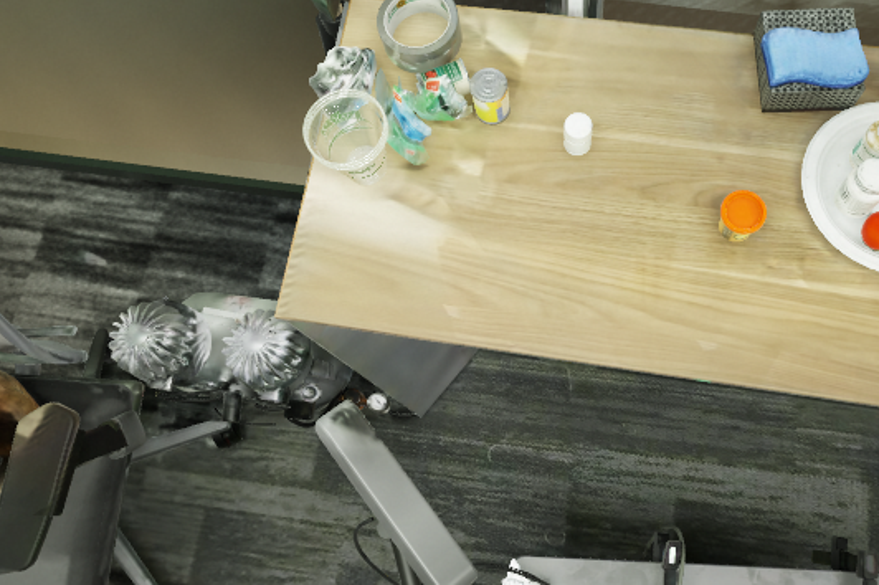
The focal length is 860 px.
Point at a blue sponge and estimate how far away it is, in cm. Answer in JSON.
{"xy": [850, 70], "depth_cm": 99.9}
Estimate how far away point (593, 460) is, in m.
1.984
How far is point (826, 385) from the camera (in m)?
0.965
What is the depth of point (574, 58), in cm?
112.0
